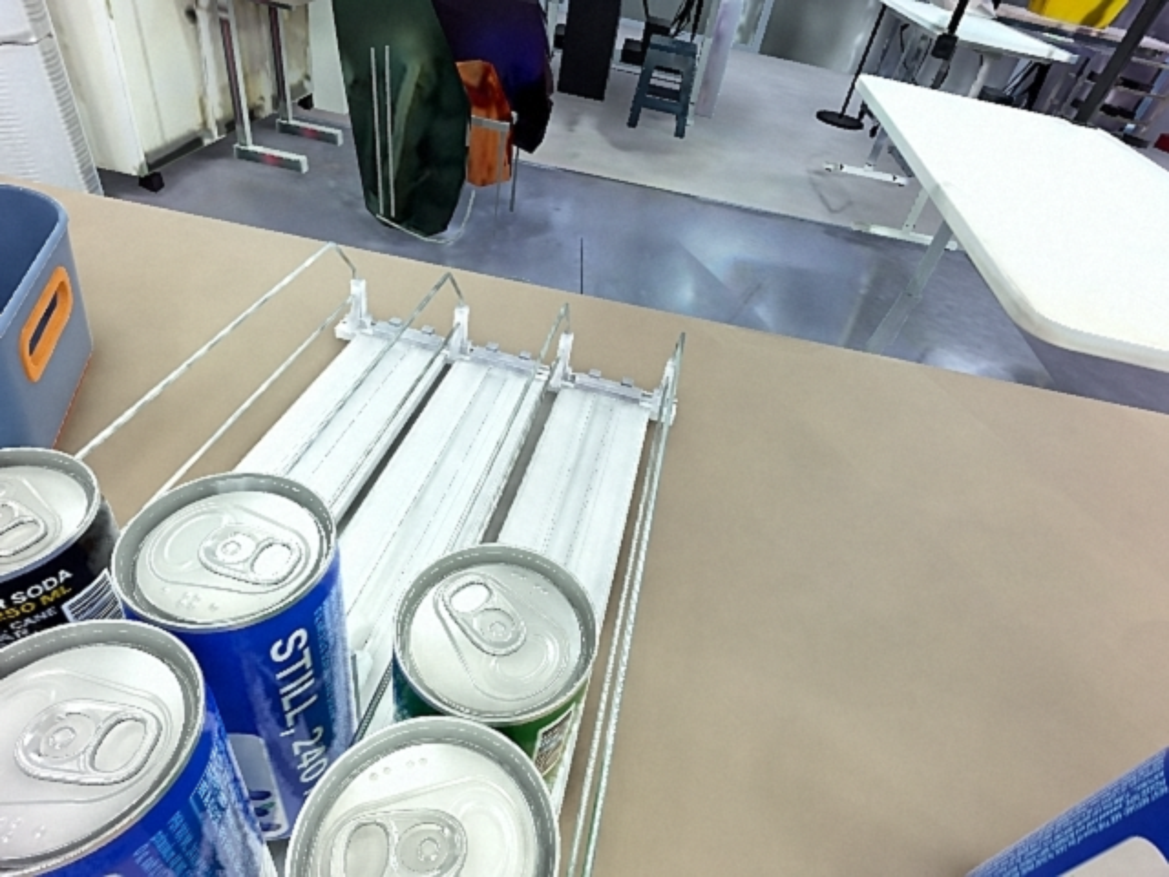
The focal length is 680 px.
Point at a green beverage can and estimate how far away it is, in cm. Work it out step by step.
Location: (512, 627)
Endpoints: (392, 620), (586, 686)
Span in the image = √((586 - 392)² + (686 - 620)²) = 205 px
Real span ≈ 5.0 cm
Depth = focal length × real span / span in the image = 680 × 5.0 / 205 = 16.6 cm
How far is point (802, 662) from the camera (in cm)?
34.9
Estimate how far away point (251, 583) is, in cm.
16.9
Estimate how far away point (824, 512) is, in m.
0.438
